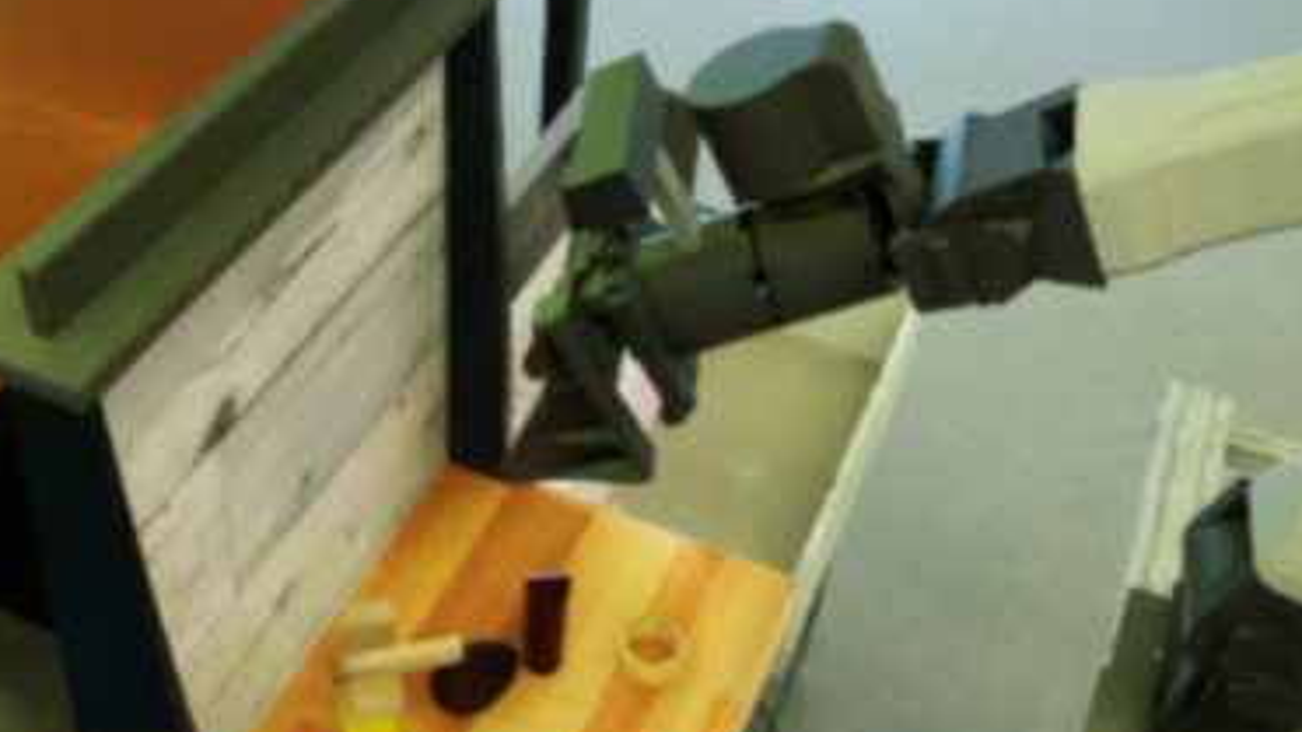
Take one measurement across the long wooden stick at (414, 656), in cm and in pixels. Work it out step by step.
Physical span ≈ 7.1 cm
Opposite edges: (329, 672), (461, 648)
Span in the image = √((461 − 329)² + (672 − 648)²) = 134 px
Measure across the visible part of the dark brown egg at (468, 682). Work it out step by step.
Physical span ≈ 5.6 cm
Opposite edges: (437, 706), (514, 648)
Span in the image = √((514 − 437)² + (706 − 648)²) = 96 px
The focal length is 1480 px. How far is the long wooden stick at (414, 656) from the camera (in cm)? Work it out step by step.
Distance from the camera = focal length × physical span / span in the image = 1480 × 7.1 / 134 = 78.4 cm
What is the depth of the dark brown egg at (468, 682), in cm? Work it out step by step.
Distance from the camera = focal length × physical span / span in the image = 1480 × 5.6 / 96 = 86.3 cm
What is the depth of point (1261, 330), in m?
1.982
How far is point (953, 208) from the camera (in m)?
0.574
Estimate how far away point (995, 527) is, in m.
1.708
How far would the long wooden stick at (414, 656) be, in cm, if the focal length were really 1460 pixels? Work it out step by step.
Distance from the camera = focal length × physical span / span in the image = 1460 × 7.1 / 134 = 77.4 cm
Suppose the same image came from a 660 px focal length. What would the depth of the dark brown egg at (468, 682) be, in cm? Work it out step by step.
Distance from the camera = focal length × physical span / span in the image = 660 × 5.6 / 96 = 38.5 cm
